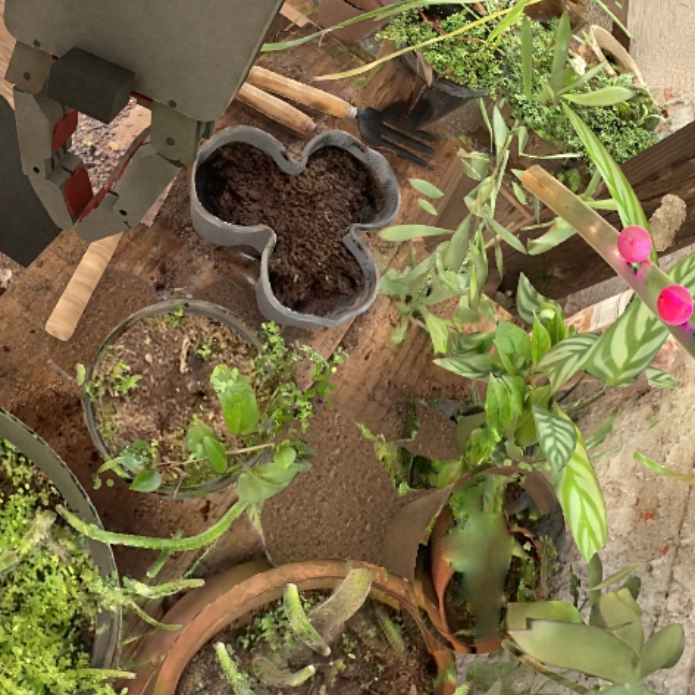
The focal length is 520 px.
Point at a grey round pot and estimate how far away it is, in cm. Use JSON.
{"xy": [199, 437], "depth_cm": 28.0}
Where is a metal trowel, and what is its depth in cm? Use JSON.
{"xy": [75, 287], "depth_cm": 41.3}
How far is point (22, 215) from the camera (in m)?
0.93
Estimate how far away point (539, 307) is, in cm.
41.2
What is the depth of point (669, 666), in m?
0.20
